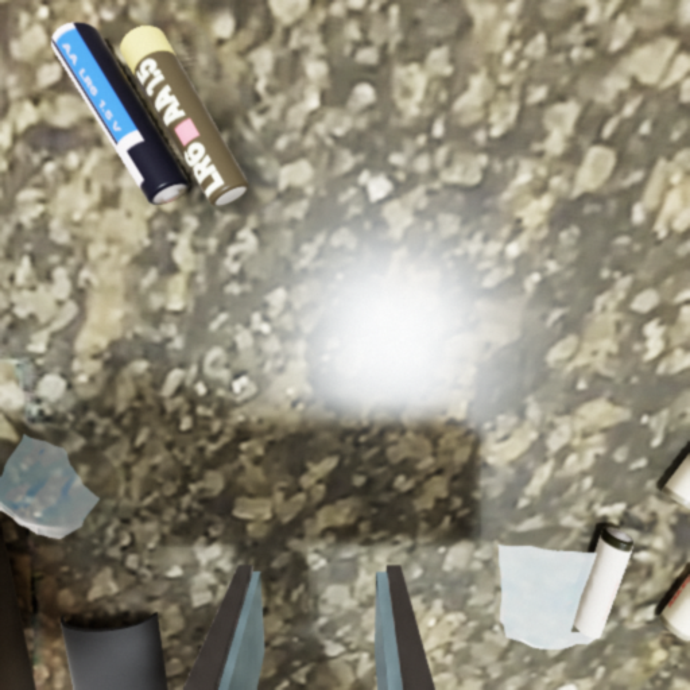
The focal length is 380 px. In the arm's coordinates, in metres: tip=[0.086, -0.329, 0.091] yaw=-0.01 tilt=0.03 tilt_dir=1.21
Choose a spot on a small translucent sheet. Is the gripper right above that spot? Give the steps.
Small translucent sheet: at (33, 477)
Going straight down, the gripper lands at: (325, 523)
Offset right in the picture ≈ -0.103 m
Offset up in the picture ≈ 0.025 m
Picture right, in the arm's axes = (cos(yaw), sin(yaw)) = (cos(-0.01), sin(-0.01)) = (1.000, -0.010)
Picture up, in the arm's axes = (-sin(yaw), cos(yaw)) = (0.010, 1.000)
Move = offset right × picture right + offset up × picture up = -0.103 × (1.000, -0.010) + 0.025 × (0.010, 1.000) = (-0.103, 0.026) m
New position = tip + move = (0.086, -0.329) + (-0.103, 0.026) = (-0.017, -0.303) m
Length of the move = √((-0.103)² + 0.026²) = 0.106 m
Lined up (within 0.02 m)? 0.106 ≥ 0.02, so no
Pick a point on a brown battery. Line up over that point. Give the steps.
Brown battery: at (227, 179)
Going straight down, the gripper lands at: (325, 523)
Offset right in the picture ≈ -0.028 m
Offset up in the picture ≈ 0.124 m
Picture right, in the arm's axes = (cos(yaw), sin(yaw)) = (cos(-0.01), sin(-0.01)) = (1.000, -0.010)
Picture up, in the arm's axes = (-sin(yaw), cos(yaw)) = (0.010, 1.000)
Move = offset right × picture right + offset up × picture up = -0.028 × (1.000, -0.010) + 0.124 × (0.010, 1.000) = (-0.027, 0.124) m
New position = tip + move = (0.086, -0.329) + (-0.027, 0.124) = (0.059, -0.205) m
Length of the move = √((-0.027)² + 0.124²) = 0.127 m
Lined up before moving (within 0.02 m)? 0.127 ≥ 0.02, so no
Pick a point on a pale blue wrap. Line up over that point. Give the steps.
Pale blue wrap: at (543, 604)
Going straight down, the gripper lands at: (325, 523)
Offset right in the picture ≈ 0.084 m
Offset up in the picture ≈ -0.028 m
Picture right, in the arm's axes = (cos(yaw), sin(yaw)) = (cos(-0.01), sin(-0.01)) = (1.000, -0.010)
Picture up, in the arm's axes = (-sin(yaw), cos(yaw)) = (0.010, 1.000)
Move = offset right × picture right + offset up × picture up = 0.084 × (1.000, -0.010) + (-0.028) × (0.010, 1.000) = (0.084, -0.029) m
New position = tip + move = (0.086, -0.329) + (0.084, -0.029) = (0.170, -0.358) m
Length of the move = √(0.084² + (-0.029)²) = 0.089 m
Lined up before moving (within 0.02 m)? 0.089 ≥ 0.02, so no
